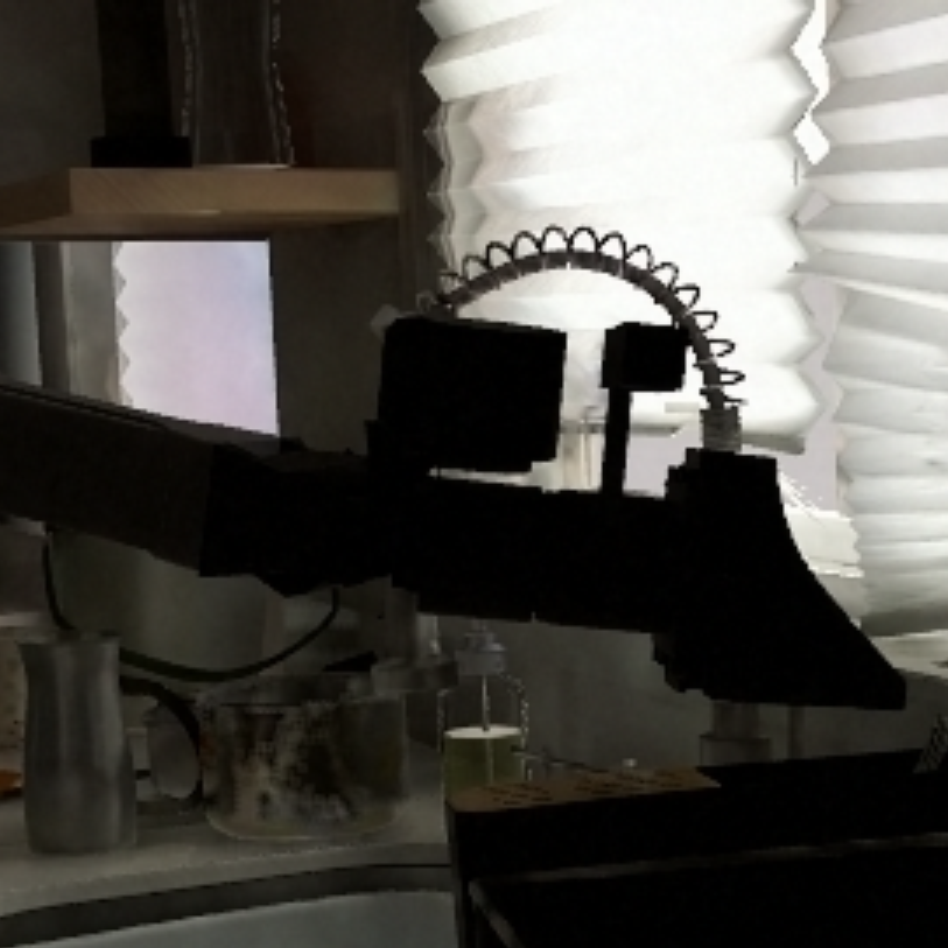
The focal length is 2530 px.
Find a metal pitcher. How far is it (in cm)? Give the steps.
Position in the image: (82, 771)
Endpoints: (105, 630), (115, 849)
Size in the image = sqrt((115 - 105)**2 + (849 - 630)**2) = 219 px
Real size ~ 16.6 cm
Distance = focal length * real size / size in the image = 2530 * 16.6 / 219 = 191.8 cm
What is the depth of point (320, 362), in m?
2.604
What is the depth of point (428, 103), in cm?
227.6
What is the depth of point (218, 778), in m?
1.937
